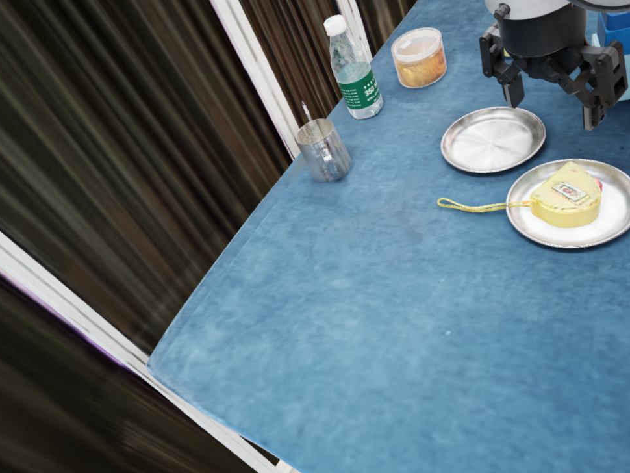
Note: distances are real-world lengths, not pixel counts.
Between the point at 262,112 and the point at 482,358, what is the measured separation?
57.3 centimetres

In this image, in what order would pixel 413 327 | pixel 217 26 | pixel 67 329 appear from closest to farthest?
1. pixel 413 327
2. pixel 67 329
3. pixel 217 26

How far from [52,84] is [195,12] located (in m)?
0.25

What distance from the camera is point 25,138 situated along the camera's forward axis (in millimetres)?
552

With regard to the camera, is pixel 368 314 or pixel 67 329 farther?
pixel 67 329

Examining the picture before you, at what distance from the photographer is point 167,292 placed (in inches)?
30.17

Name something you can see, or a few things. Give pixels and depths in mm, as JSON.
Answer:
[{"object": "clear round jar", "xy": [412, 77], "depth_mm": 822}, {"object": "yellow wedge", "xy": [560, 204], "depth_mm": 536}, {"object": "metal plate", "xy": [477, 146], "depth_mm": 689}, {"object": "clear water bottle", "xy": [351, 76], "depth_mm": 771}]

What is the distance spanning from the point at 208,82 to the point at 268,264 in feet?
0.99

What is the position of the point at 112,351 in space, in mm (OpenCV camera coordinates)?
(-290, 165, 682)

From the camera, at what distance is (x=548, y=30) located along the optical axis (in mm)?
421

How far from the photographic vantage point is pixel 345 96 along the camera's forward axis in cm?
81.0

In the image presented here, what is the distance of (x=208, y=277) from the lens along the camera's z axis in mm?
707

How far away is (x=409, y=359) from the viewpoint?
1.704ft

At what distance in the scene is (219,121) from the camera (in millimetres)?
784

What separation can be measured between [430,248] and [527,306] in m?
0.14

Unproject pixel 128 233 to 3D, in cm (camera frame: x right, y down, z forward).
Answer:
(-26.8, -0.4, 68.8)

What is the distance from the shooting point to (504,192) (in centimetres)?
62.0

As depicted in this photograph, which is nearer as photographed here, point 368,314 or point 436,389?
point 436,389
